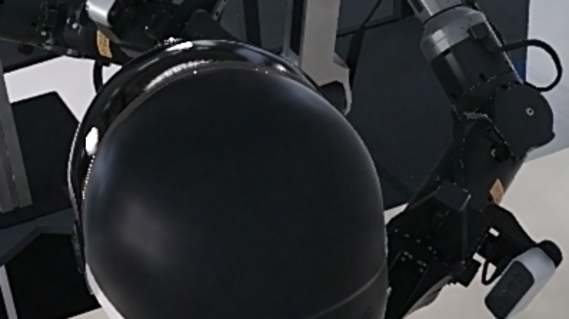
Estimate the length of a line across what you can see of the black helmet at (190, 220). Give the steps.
Actual size ≈ 21.8 cm
Edge pixels: (71, 230), (382, 204)
Size in pixels = √((382 − 71)² + (230 − 204)²) = 312 px
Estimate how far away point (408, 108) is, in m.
2.317
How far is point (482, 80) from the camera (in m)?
0.845
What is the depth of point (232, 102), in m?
0.686
